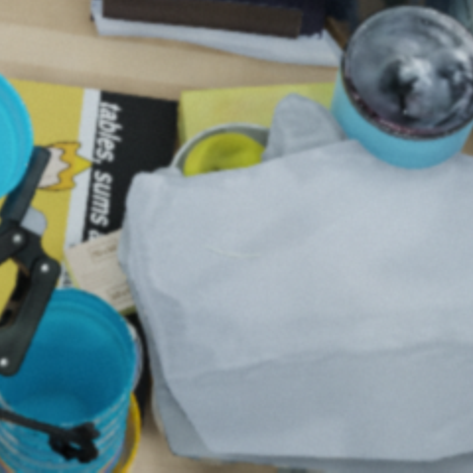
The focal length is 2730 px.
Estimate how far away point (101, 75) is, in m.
1.782
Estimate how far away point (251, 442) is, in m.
1.597
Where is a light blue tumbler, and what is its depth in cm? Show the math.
Position in the image: (385, 83)
Endpoints: (373, 155), (445, 12)
Size in pixels = sqrt((445 - 373)^2 + (155 - 12)^2) = 160 px
True size ≈ 9.5 cm
Depth = focal length * true size / size in pixels = 2730 * 9.5 / 160 = 162.1 cm
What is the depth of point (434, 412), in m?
1.596
